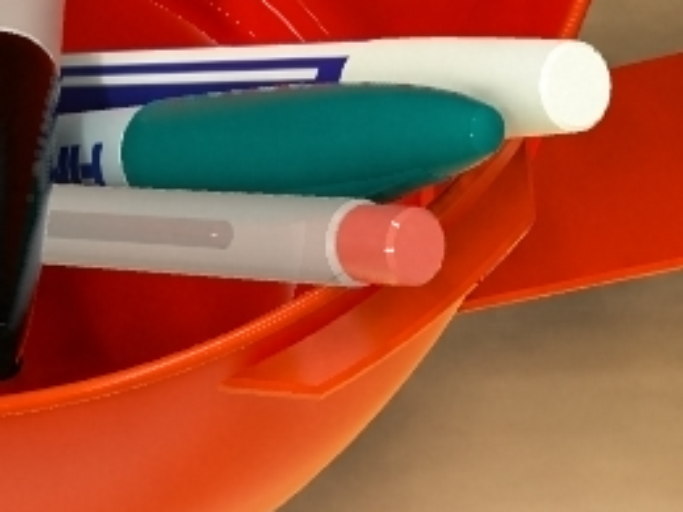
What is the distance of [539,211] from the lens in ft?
1.507

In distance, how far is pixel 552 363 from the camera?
46.7 cm

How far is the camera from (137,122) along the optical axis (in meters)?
0.403

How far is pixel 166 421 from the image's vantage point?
0.385 m

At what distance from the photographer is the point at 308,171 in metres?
0.381

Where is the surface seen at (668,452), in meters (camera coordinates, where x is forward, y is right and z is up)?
(0.460, 0.036, -0.022)

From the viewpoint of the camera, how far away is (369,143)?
1.227ft

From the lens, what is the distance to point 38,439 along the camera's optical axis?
380mm

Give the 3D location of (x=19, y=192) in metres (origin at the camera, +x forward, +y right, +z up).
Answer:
(0.387, -0.030, 0.006)

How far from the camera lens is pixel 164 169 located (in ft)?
1.306

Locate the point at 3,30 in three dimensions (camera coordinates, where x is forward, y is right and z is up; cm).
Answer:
(41.2, -3.4, 2.3)

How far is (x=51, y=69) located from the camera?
1.350 feet
